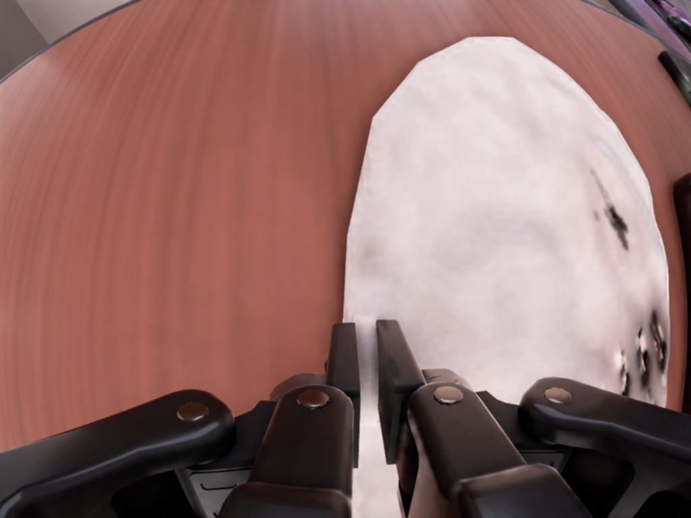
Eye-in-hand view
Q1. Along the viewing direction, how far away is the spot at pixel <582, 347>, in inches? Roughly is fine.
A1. Around 4 inches

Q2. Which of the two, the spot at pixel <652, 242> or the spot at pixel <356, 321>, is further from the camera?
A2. The spot at pixel <652, 242>

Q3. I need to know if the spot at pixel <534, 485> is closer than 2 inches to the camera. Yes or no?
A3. Yes

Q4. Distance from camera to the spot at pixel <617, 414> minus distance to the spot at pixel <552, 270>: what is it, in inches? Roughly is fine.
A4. Around -3 inches

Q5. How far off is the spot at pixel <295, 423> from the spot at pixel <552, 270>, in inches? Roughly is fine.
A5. Around 5 inches

